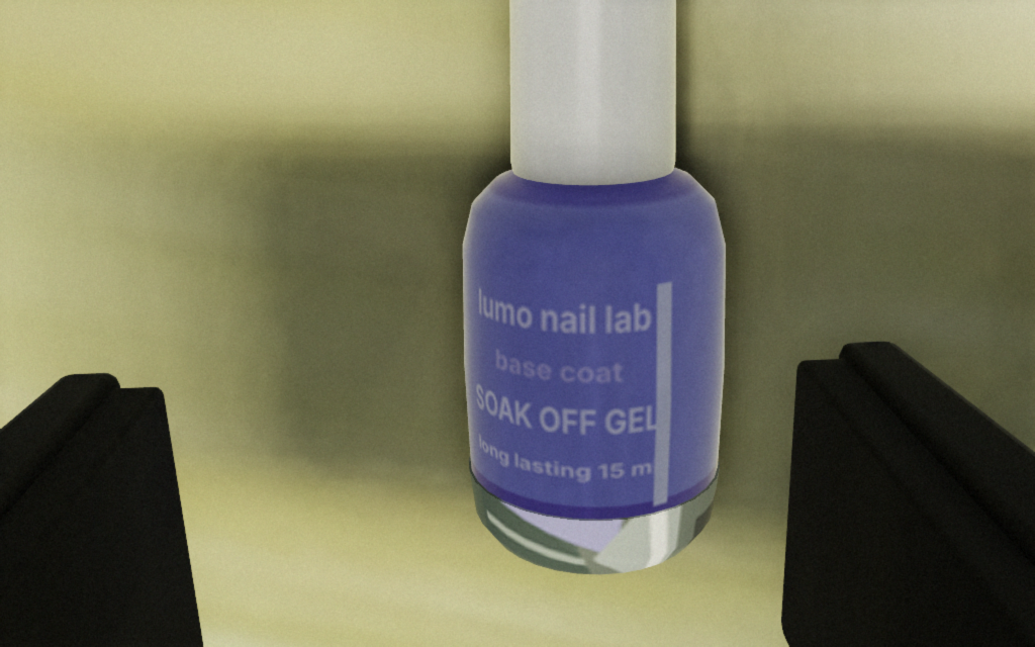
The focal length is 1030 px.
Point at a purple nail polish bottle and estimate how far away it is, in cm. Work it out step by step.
Pixel: (546, 363)
Edge pixels: (594, 185), (594, 573)
Apparent span = 573 − 185 = 388 px
True span ≈ 4.1 cm
Depth = focal length × true span / apparent span = 1030 × 4.1 / 388 = 10.9 cm
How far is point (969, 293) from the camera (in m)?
0.120
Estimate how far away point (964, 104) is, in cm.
11.3
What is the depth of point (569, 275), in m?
0.099
